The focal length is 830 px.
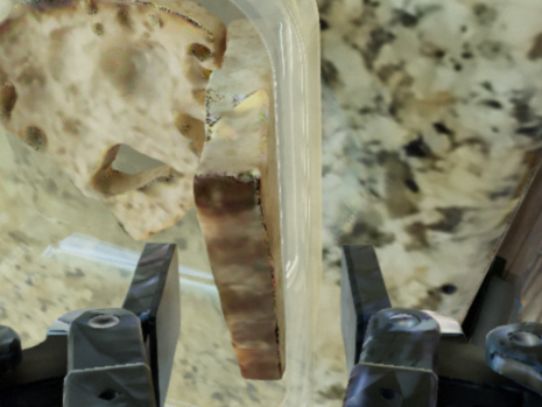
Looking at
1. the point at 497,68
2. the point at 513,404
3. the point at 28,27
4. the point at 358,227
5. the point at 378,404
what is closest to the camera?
the point at 378,404

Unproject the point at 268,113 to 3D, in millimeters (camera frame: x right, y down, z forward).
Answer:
(-1, -20, 181)

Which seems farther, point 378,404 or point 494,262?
point 494,262

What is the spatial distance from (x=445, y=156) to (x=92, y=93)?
0.115m

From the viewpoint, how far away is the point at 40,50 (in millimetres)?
266

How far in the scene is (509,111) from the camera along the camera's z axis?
0.239 metres

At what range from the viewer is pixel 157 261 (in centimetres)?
16.9

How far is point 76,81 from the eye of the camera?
0.270m

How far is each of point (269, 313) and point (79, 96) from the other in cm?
12.4

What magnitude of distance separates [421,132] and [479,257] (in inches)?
1.93

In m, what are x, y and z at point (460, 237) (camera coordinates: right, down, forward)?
(0.062, 0.011, 0.269)

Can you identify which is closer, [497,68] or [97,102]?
[497,68]

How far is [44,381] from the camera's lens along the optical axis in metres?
0.131

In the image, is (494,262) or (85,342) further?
(494,262)

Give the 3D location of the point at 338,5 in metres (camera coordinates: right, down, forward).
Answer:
(0.020, -0.058, 0.242)

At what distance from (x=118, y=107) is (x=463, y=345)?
0.528 ft

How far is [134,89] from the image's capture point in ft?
0.874

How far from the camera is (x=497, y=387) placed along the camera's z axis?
12.9 cm

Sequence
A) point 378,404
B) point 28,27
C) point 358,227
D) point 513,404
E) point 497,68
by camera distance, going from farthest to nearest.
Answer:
1. point 358,227
2. point 28,27
3. point 497,68
4. point 513,404
5. point 378,404

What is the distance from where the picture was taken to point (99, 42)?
256 mm

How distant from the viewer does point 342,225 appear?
28.6 cm

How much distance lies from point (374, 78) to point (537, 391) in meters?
0.143
